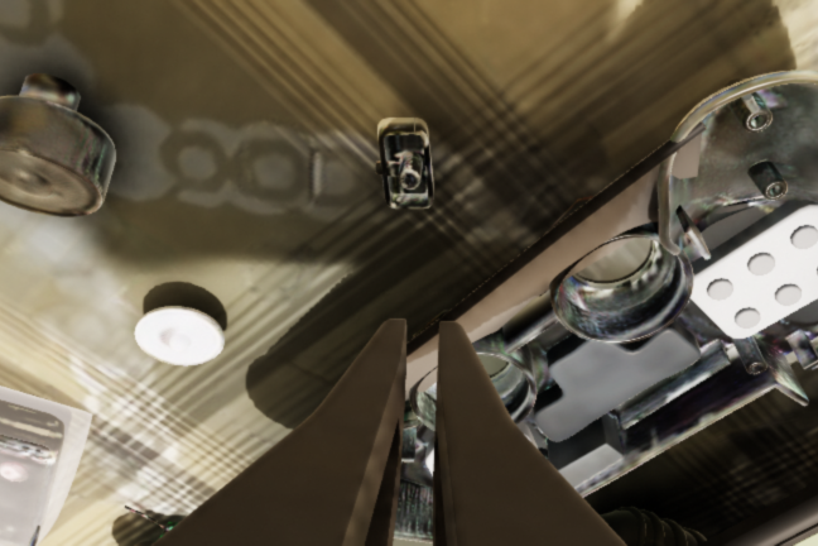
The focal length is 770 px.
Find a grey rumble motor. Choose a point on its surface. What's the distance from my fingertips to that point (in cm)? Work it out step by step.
Where the fingertips would meet: at (422, 350), depth: about 12.0 cm
Grey rumble motor: at (28, 147), depth: about 14.3 cm
Forward = object depth - fingertip depth = 14.3 - 12.0 = 2.3 cm
Right of the fingertips: about -7.4 cm
Down from the fingertips: about -3.6 cm
Distance = sqrt(forward^2 + right^2 + down^2) = sqrt(2.3^2 + (-7.4)^2 + (-3.6)^2) = 8.5 cm
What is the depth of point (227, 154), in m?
0.168
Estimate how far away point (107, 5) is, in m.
0.150
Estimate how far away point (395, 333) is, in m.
0.108
